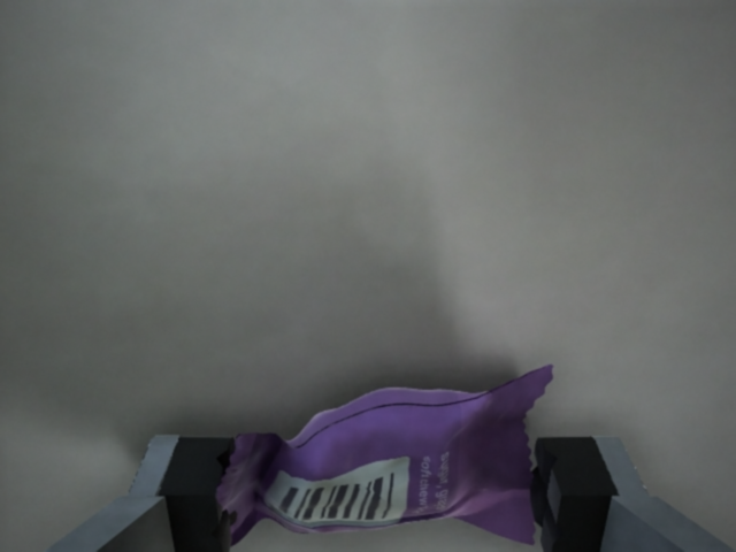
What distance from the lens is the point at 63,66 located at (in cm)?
11.5

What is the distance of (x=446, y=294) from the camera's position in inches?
5.15

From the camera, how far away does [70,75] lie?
0.379 ft

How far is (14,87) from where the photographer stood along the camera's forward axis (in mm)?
116

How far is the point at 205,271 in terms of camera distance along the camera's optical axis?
12.9cm

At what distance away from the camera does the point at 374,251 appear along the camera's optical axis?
127 millimetres

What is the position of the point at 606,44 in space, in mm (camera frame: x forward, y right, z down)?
(114, 39, -38)

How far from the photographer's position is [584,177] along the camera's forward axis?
0.12 metres

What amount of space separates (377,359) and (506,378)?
0.03 meters

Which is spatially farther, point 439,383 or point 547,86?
point 439,383

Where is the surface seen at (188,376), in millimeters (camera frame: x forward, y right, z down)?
(137, -36, 20)

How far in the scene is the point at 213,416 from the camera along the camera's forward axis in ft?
0.46

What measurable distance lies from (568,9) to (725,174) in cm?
4.1

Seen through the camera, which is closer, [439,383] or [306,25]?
[306,25]
